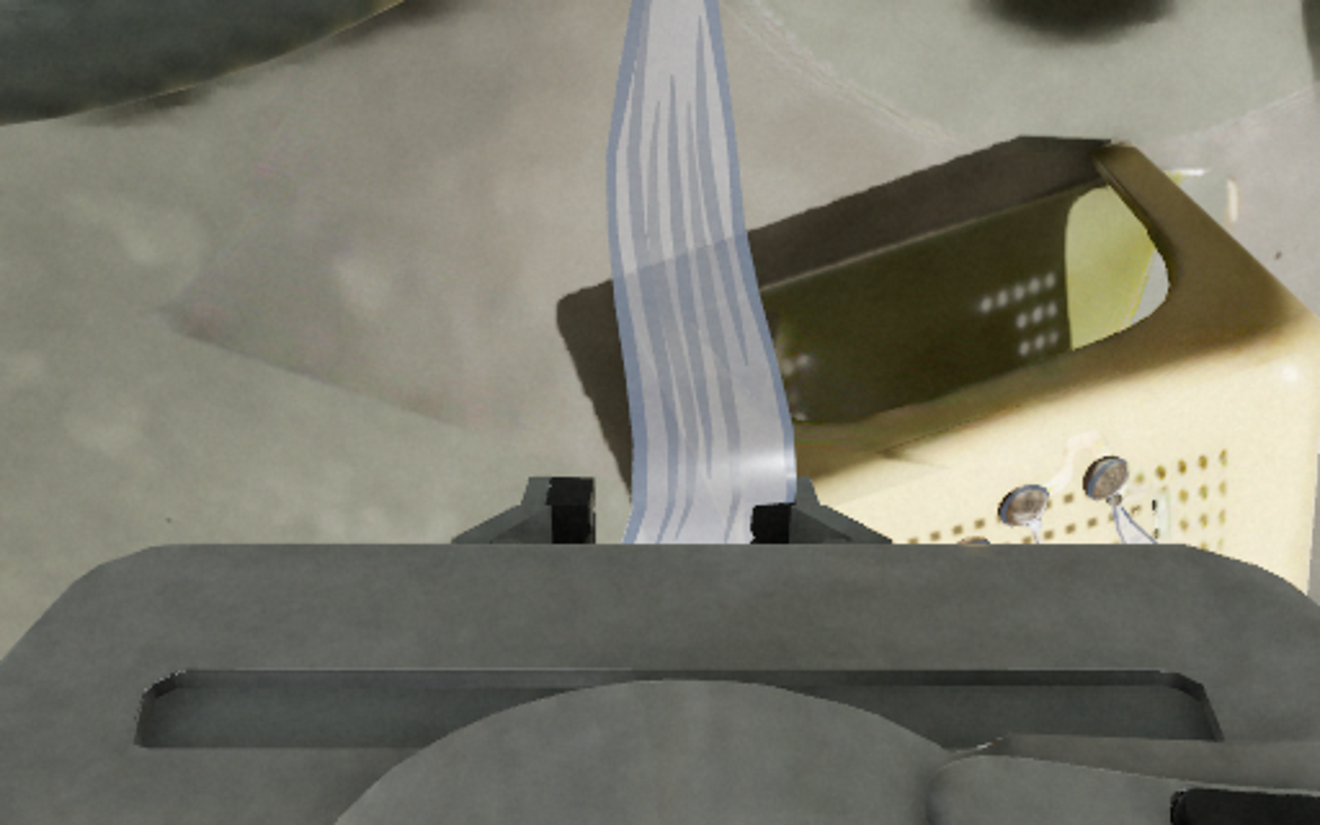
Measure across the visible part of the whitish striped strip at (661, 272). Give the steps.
True size ≈ 2.9 cm
Endpoints: (611, 275), (754, 268)
Size in pixels = √((754 - 611)² + (275 - 268)²) = 143 px
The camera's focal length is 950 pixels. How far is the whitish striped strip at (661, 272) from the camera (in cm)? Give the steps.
Depth = focal length · true size / size in pixels = 950 · 2.9 / 143 = 19.3 cm
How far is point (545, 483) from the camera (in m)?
0.210
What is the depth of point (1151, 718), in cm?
12.8
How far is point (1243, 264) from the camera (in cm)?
46.1
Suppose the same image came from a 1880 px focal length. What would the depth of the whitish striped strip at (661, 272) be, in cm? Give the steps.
Depth = focal length · true size / size in pixels = 1880 · 2.9 / 143 = 38.1 cm
